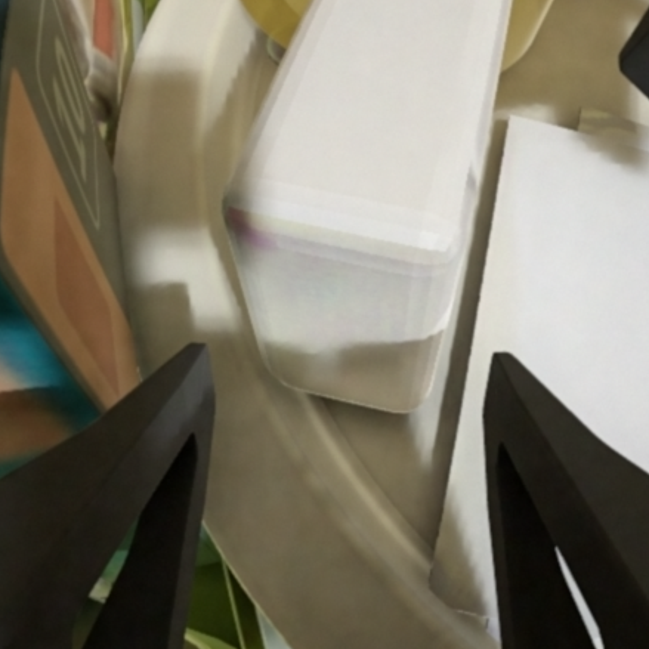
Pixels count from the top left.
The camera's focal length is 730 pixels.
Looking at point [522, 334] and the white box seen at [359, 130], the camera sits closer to the white box seen at [359, 130].
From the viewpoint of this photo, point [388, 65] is 11.7 cm away.
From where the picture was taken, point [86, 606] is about 16.1 cm away.
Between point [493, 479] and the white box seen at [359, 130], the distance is 5.8 cm.
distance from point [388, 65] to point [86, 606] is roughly 13.7 cm
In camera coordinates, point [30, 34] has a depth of 10.5 cm.
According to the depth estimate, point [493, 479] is 10.9 cm from the camera.
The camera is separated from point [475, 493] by 15.0 cm.
